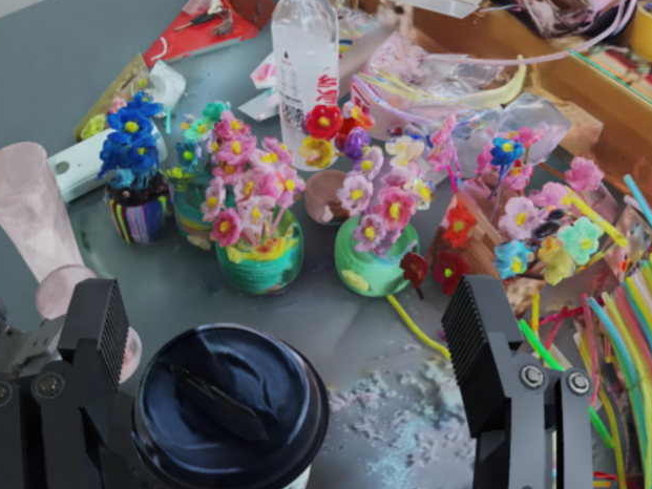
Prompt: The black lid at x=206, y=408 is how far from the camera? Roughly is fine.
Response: about 21 centimeters

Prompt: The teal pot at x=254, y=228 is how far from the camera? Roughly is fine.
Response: about 42 centimeters

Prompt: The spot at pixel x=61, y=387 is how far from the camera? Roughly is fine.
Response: about 8 centimeters

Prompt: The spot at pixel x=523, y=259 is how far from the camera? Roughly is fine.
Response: about 35 centimeters

